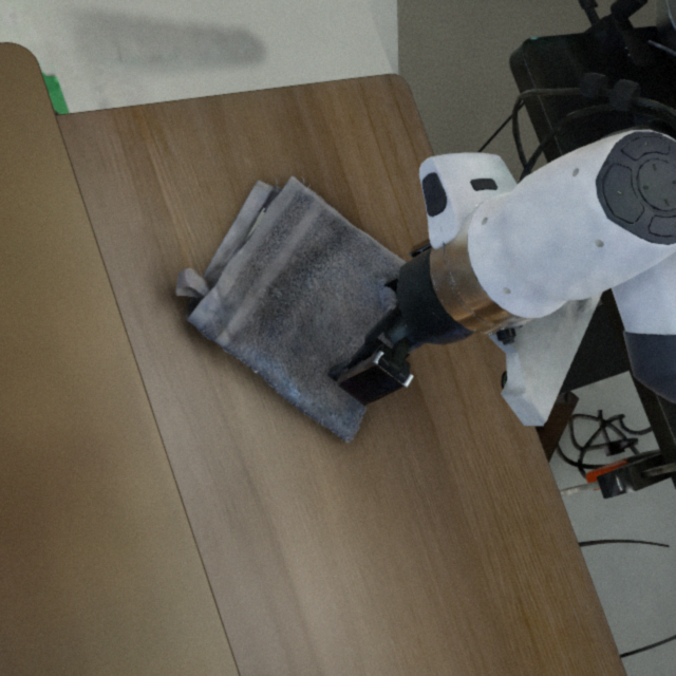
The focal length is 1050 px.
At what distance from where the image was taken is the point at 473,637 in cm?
88.1

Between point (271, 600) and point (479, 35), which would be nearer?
point (271, 600)

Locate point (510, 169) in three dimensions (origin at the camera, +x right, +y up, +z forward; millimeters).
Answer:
(332, 324, 2012)

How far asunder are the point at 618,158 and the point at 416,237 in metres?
0.377

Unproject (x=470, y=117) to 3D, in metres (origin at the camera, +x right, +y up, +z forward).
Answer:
(0.253, 0.421, 1.999)

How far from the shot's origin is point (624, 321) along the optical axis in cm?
70.6

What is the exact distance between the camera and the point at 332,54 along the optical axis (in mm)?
1885

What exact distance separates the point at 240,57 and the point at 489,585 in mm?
1165

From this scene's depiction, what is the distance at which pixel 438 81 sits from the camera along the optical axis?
1.985m

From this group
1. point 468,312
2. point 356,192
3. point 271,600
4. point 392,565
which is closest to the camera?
point 468,312

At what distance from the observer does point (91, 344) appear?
659 mm

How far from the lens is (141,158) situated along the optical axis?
854mm

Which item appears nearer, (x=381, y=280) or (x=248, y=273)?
(x=248, y=273)

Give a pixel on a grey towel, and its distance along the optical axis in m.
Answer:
(298,257), 0.876 m

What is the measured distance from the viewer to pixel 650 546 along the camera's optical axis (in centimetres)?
193.0

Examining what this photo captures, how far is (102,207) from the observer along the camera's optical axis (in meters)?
0.827

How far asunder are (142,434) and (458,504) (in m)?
0.349

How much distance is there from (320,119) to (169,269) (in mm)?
216
